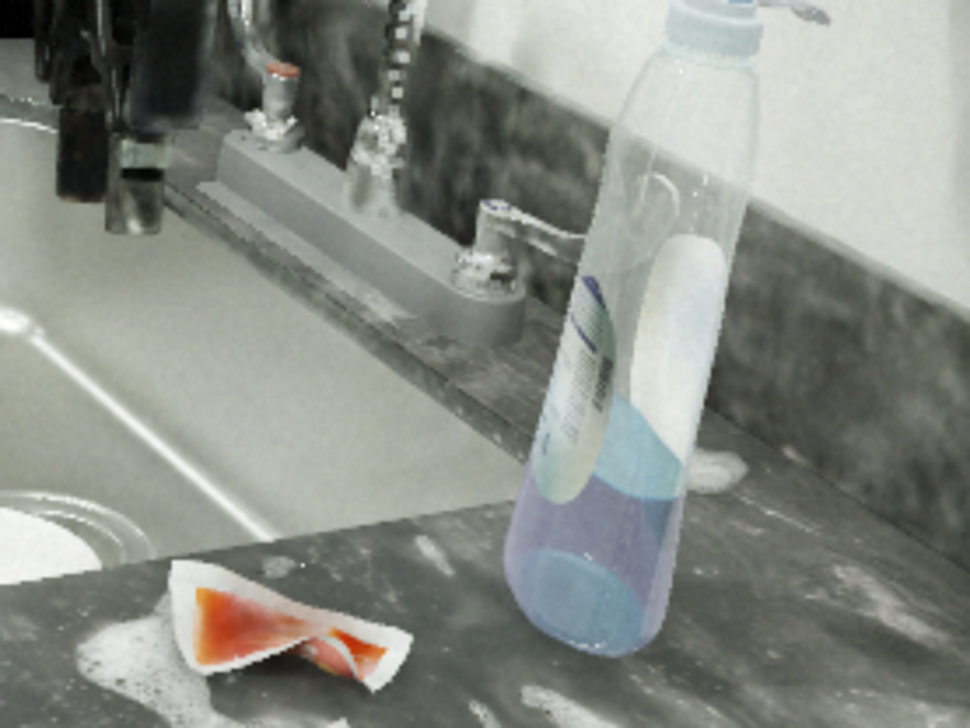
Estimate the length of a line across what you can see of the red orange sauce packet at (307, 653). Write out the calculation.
True span ≈ 8.0 cm
Endpoints: (171, 606), (388, 681)
Span in pixels = √((388 − 171)² + (681 − 606)²) = 230 px
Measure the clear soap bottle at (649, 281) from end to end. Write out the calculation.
True span ≈ 21.6 cm
Endpoints: (570, 646), (700, 49)
Span in pixels = √((700 − 570)² + (646 − 49)²) = 611 px
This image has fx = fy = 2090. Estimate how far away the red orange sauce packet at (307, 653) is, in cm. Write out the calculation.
Distance from the camera = focal length × true span ÷ span in pixels = 2090 × 8.0 ÷ 230 = 72.7 cm
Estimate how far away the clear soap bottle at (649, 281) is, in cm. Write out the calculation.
Distance from the camera = focal length × true span ÷ span in pixels = 2090 × 21.6 ÷ 611 = 73.9 cm
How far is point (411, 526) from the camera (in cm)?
85.1
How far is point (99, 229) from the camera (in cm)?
123.1
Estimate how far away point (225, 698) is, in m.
0.711
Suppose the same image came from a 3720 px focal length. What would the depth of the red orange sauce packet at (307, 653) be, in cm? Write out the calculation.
Distance from the camera = focal length × true span ÷ span in pixels = 3720 × 8.0 ÷ 230 = 129.4 cm
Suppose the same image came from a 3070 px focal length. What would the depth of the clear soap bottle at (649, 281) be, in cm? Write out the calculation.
Distance from the camera = focal length × true span ÷ span in pixels = 3070 × 21.6 ÷ 611 = 108.5 cm
